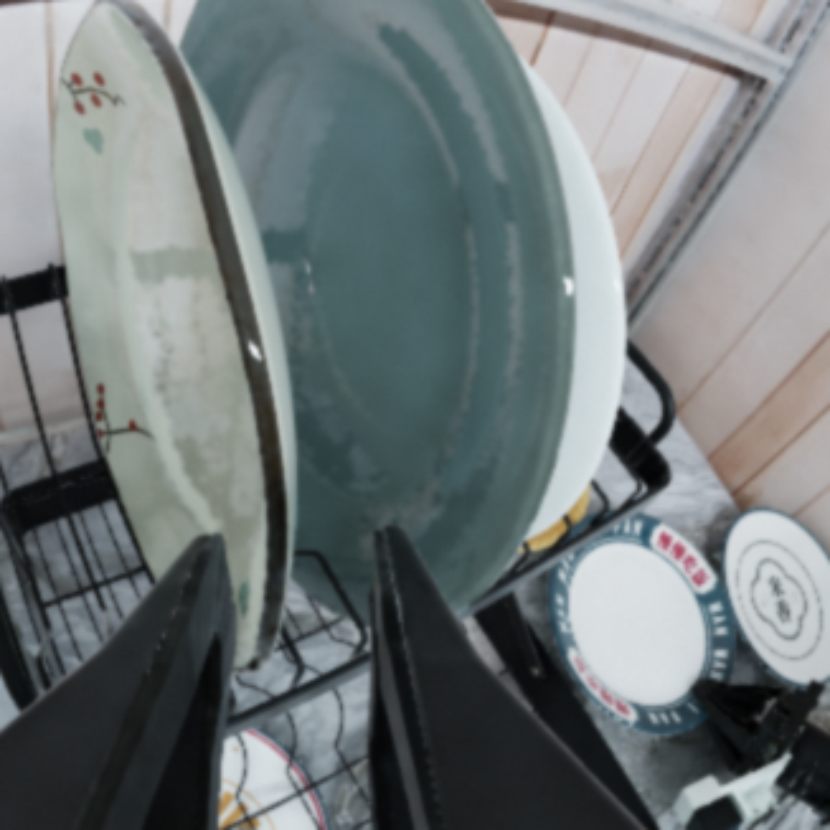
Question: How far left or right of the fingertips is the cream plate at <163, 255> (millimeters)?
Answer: left 43 millimeters

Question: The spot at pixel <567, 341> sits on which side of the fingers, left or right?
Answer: right

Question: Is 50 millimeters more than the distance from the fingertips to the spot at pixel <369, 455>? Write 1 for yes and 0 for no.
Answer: 0

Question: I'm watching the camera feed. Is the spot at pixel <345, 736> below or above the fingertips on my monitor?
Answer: below

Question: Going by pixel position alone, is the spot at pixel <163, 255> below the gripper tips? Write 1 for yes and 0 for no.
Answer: 0

